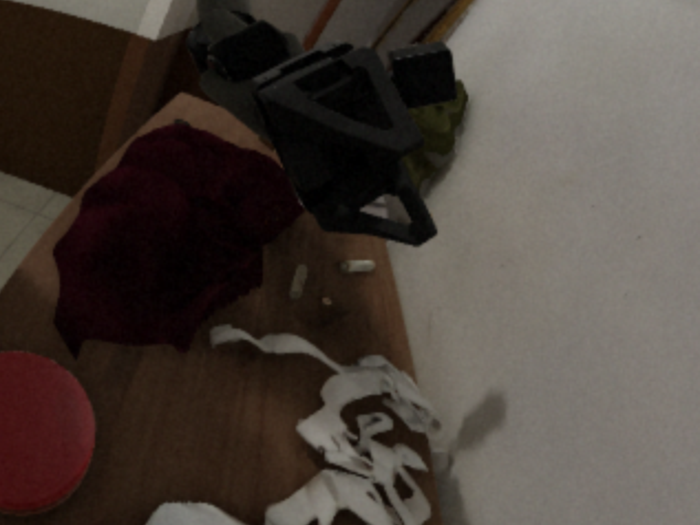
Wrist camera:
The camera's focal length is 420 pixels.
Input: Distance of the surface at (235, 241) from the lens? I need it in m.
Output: 0.433
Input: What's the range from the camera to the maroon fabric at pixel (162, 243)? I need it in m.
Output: 0.374
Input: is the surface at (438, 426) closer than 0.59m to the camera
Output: Yep
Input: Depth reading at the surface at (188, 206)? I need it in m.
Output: 0.409
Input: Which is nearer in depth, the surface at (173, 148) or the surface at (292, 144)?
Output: surface at (292, 144)
